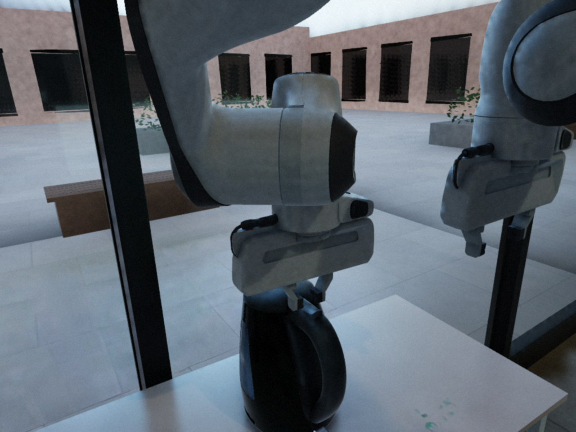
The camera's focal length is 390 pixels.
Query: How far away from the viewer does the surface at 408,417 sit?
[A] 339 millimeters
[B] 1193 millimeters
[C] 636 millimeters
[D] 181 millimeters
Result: C
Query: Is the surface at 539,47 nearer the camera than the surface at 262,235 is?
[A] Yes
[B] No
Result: A
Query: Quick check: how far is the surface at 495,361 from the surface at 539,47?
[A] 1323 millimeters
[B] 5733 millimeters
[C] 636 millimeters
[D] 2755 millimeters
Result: C
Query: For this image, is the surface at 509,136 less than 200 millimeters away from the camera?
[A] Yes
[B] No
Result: B
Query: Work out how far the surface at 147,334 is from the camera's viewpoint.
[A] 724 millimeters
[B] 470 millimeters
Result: A
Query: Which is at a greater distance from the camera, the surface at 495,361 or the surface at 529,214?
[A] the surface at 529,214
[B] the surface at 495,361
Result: B
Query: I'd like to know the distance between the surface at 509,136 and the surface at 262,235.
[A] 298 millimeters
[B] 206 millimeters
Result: A
